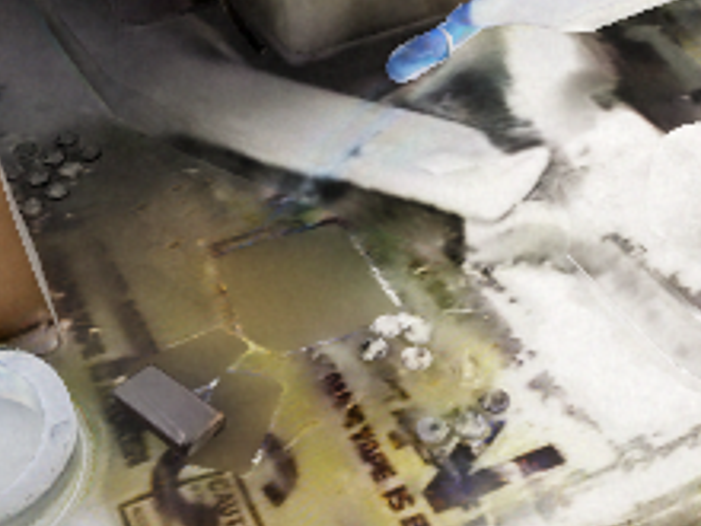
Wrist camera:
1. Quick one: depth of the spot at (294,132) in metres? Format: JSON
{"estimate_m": 0.464}
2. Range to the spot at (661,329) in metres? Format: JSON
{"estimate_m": 0.372}
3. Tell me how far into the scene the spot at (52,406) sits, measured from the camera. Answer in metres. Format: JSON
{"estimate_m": 0.355}
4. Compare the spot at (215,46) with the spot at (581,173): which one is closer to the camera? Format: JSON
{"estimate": "spot at (581,173)"}
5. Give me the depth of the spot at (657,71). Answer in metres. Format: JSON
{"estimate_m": 0.483}
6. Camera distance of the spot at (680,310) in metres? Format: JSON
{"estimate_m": 0.360}
